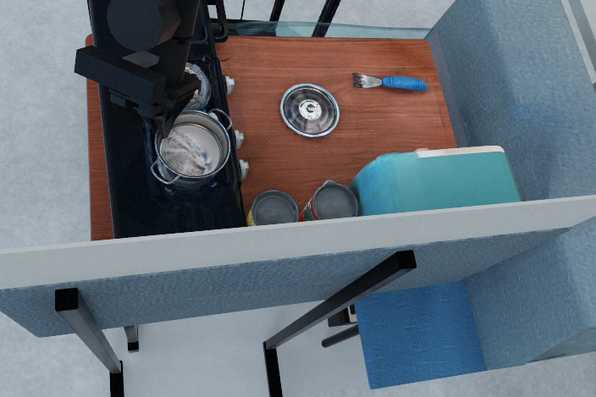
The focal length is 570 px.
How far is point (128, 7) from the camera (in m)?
0.543
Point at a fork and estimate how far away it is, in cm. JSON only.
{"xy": [372, 84], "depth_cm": 95.8}
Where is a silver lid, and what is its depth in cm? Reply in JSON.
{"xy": [296, 111], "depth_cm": 90.4}
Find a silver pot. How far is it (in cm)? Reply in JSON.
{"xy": [190, 157], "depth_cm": 76.9}
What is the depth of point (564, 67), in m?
0.935
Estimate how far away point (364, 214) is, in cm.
77.5
